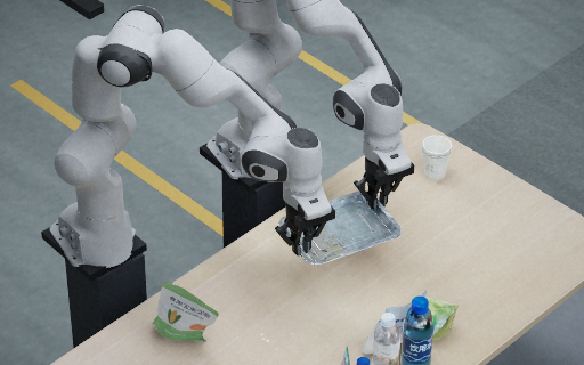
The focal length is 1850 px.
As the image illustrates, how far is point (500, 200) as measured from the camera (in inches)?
184.31

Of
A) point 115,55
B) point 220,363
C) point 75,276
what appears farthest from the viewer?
point 75,276

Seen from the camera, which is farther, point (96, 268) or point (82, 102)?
point (96, 268)

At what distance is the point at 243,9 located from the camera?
4.400 metres

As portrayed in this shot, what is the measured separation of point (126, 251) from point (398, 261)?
2.179ft

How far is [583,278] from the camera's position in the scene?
14.658 feet

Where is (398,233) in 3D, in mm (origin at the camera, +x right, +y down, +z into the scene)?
(253, 120, 4373)

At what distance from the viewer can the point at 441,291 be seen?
4.430 m

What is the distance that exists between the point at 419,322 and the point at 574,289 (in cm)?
52.3

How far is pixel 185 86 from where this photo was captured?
158.38 inches

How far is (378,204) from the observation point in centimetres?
444.8

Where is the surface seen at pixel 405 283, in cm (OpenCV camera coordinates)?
(27.4, 24.3, 444.9)

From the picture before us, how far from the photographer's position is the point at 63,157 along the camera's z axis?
419.5cm

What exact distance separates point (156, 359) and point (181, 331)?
0.286 ft

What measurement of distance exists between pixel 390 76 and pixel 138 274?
2.626 feet

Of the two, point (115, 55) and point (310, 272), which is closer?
point (115, 55)

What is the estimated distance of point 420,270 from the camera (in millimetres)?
4483
